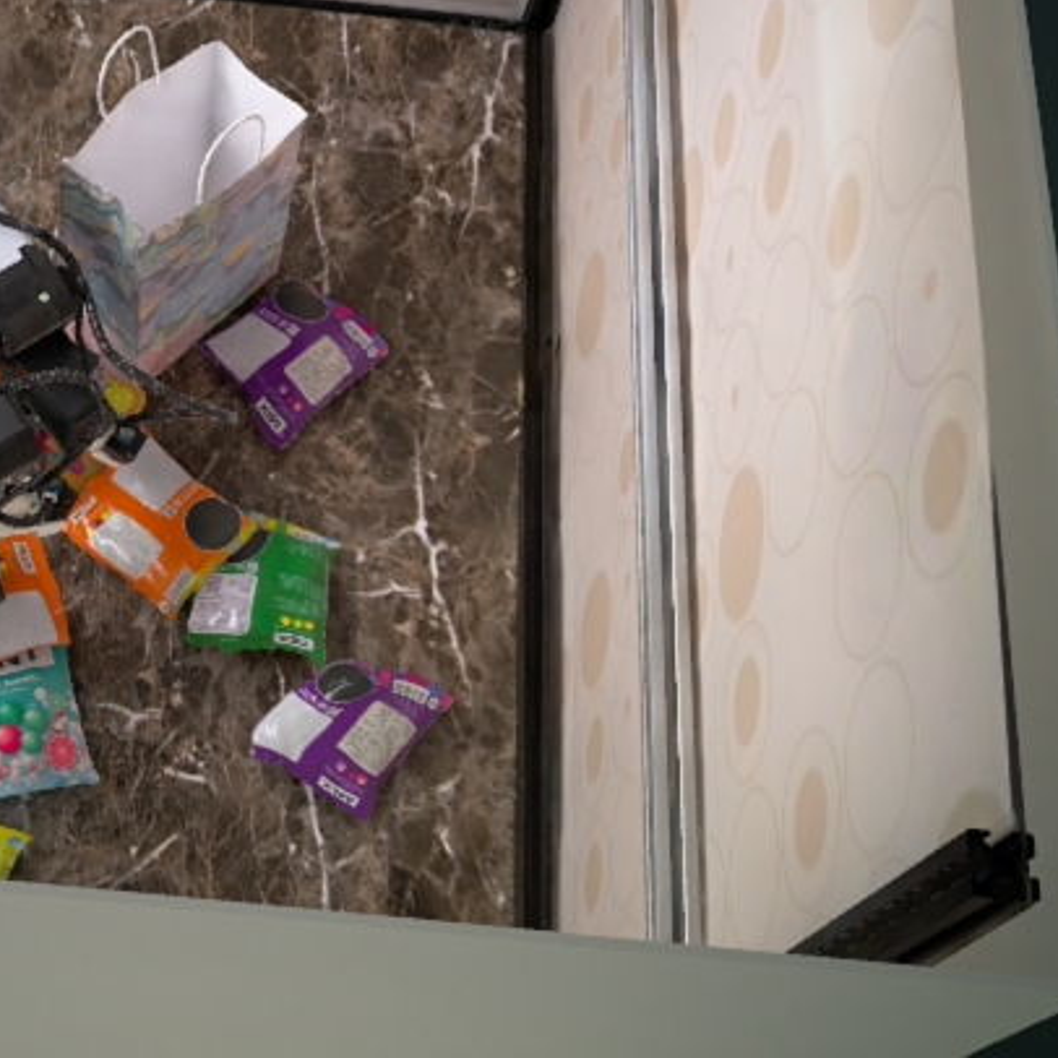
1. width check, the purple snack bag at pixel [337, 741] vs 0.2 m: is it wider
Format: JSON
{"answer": false}
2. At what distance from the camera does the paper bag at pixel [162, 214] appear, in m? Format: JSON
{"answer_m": 2.05}
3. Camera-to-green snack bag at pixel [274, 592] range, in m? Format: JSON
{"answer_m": 1.87}
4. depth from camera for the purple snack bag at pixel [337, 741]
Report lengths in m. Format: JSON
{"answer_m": 1.82}
